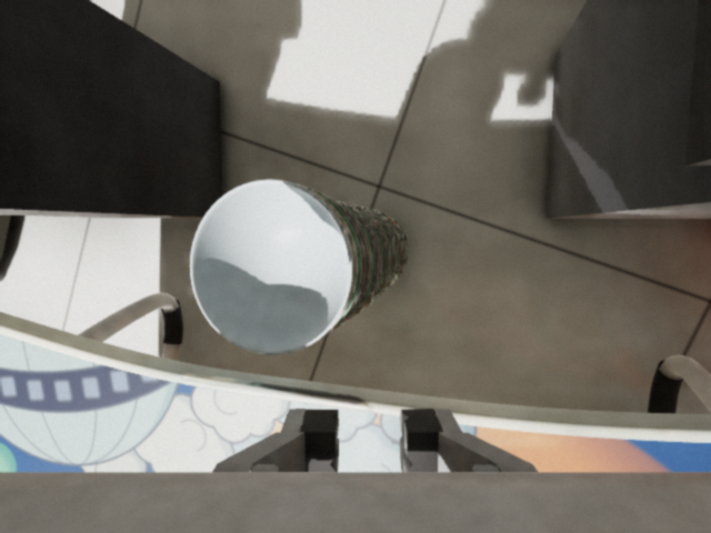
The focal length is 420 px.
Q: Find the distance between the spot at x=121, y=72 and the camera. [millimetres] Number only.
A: 305
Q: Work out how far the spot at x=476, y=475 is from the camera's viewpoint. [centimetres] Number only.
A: 7.5
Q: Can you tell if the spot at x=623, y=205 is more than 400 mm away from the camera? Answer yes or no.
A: no
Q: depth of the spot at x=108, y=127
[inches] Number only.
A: 11.6
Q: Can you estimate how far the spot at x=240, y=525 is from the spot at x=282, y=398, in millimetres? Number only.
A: 96
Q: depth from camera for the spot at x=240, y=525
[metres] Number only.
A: 0.062
